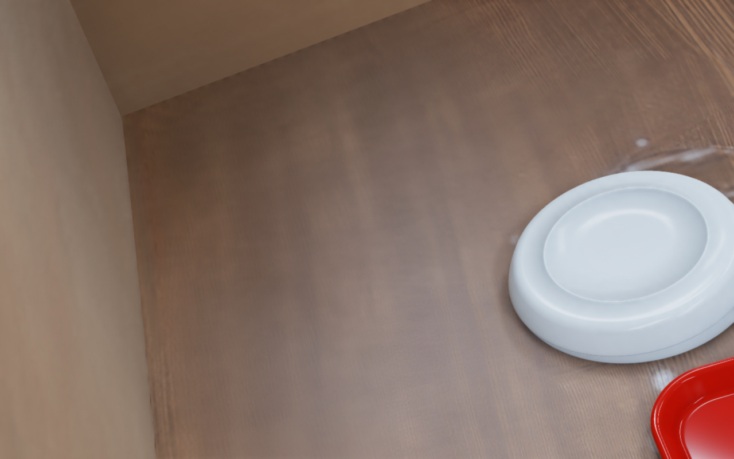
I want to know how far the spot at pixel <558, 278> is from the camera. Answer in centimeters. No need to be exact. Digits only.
113

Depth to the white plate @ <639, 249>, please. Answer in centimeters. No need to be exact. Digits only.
112

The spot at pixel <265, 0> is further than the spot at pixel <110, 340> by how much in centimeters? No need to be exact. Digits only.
33

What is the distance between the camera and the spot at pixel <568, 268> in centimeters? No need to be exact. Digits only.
113

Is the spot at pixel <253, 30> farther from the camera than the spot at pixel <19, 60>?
Yes

